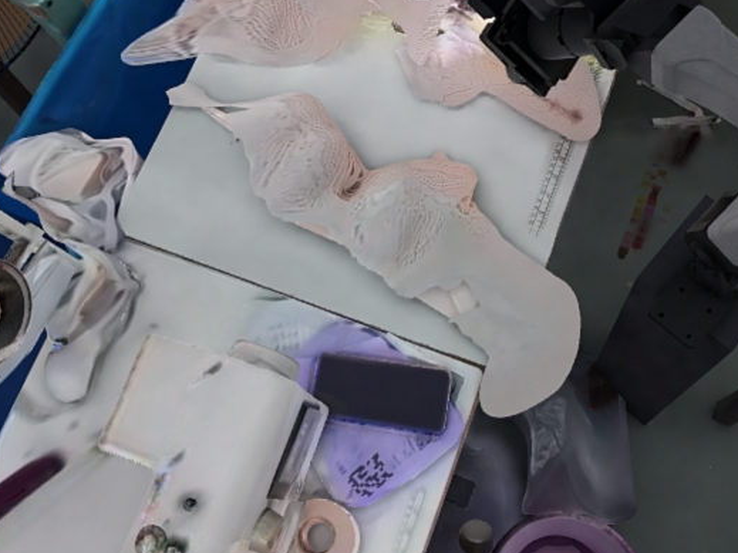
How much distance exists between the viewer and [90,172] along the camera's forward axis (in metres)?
1.270

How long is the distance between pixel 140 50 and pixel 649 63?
2.601 feet

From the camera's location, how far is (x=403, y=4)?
4.173ft

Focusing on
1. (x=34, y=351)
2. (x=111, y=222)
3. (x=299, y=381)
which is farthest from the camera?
(x=34, y=351)

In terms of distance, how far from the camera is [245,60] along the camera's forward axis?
1289 millimetres

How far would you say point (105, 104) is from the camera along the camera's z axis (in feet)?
4.773

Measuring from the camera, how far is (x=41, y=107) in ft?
4.387

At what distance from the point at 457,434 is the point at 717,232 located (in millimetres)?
375

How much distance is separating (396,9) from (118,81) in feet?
1.493

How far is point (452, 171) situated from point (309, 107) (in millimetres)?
197

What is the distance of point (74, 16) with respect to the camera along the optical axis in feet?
4.442

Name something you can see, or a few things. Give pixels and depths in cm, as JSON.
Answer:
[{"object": "purple sheet", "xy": [347, 448], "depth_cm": 114.4}, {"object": "black phone", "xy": [366, 380], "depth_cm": 115.0}]

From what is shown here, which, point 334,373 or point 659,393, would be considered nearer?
point 334,373

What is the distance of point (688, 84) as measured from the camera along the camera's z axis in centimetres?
79.9

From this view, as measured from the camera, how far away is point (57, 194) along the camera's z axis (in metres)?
1.282

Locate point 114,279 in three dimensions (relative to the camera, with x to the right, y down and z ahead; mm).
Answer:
(-318, 3, 1232)

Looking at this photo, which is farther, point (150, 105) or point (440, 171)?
point (150, 105)

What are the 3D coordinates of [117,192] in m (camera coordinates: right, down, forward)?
(-0.326, -0.110, 1.273)
